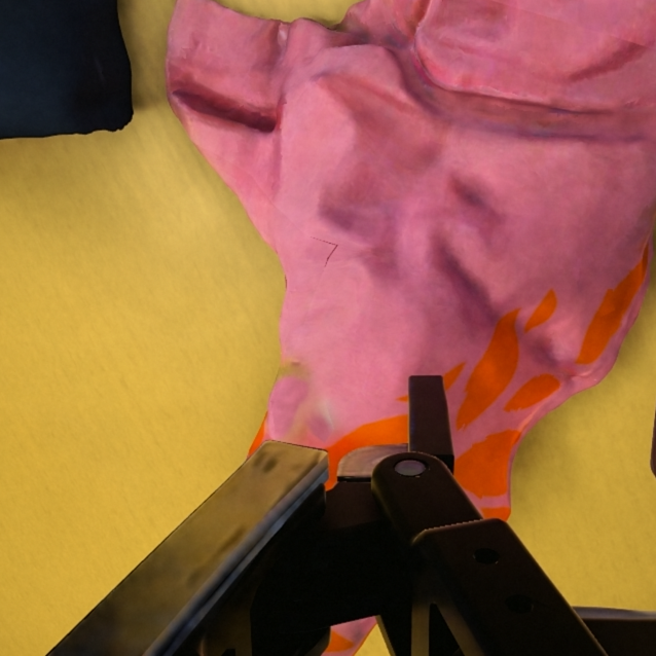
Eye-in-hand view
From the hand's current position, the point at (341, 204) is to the left.
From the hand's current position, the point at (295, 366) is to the left.
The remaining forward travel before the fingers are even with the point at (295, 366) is 2 inches.
